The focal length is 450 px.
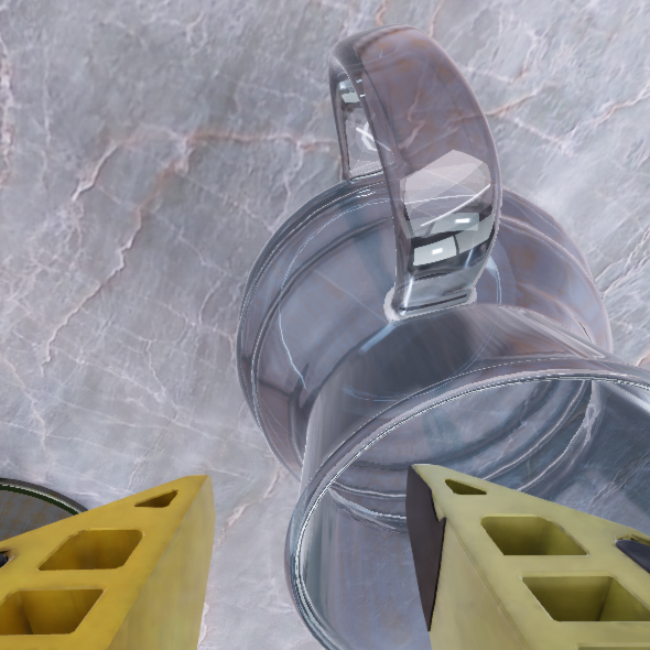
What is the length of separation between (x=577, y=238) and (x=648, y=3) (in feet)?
0.224

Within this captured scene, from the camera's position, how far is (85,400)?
6.75 inches

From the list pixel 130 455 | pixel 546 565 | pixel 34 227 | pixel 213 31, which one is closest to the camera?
pixel 546 565

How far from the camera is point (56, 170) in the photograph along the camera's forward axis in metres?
0.132

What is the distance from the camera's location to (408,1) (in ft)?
0.393

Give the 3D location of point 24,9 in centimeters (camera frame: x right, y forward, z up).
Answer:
(-8.3, 11.2, 8.7)

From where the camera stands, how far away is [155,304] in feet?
0.510

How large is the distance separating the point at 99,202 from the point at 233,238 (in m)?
0.044

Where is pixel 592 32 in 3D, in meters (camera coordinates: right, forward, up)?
(0.076, 0.128, 0.084)

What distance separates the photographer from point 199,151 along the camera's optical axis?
133 mm

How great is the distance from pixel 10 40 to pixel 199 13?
0.179ft

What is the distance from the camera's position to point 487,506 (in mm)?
72

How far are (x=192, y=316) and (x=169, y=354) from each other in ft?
0.061

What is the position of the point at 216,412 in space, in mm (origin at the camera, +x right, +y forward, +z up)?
(-44, 178, -34)

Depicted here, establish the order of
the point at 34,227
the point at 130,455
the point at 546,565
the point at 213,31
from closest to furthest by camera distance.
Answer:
the point at 546,565
the point at 213,31
the point at 34,227
the point at 130,455

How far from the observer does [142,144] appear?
13.1 cm

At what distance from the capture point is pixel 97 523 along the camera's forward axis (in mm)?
67

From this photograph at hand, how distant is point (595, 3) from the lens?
0.124 meters

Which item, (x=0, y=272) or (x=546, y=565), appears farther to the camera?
(x=0, y=272)

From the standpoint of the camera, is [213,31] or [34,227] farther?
[34,227]

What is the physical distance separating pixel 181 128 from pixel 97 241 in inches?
1.88

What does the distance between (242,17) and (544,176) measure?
10.5cm
